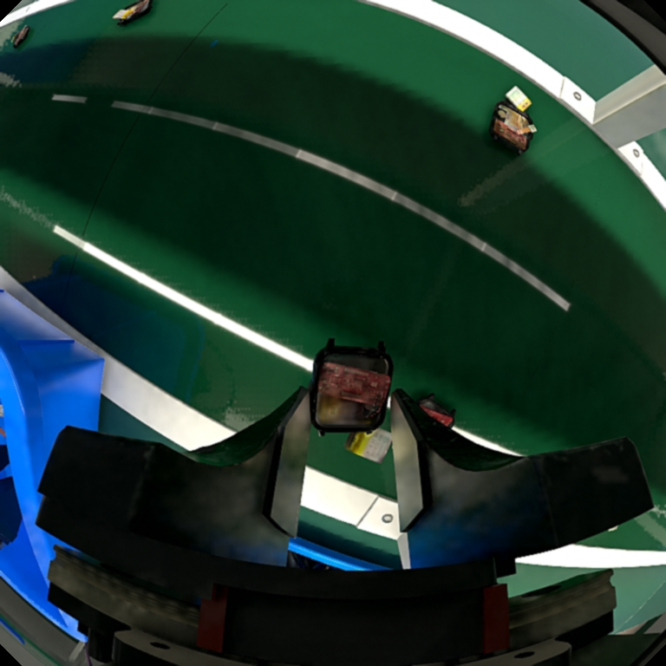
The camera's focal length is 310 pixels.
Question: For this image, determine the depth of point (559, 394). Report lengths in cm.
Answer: The camera is 22.5 cm from point (559, 394).

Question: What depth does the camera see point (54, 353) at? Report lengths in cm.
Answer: Point (54, 353) sits about 17.5 cm away.

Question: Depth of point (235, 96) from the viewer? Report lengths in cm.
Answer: 19.8 cm, roughly.

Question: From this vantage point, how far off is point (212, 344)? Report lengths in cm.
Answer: 22.5 cm, roughly.

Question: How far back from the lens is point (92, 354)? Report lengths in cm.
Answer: Estimated at 21.7 cm.

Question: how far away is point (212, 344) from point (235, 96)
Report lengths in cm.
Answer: I'd say 20.4 cm.

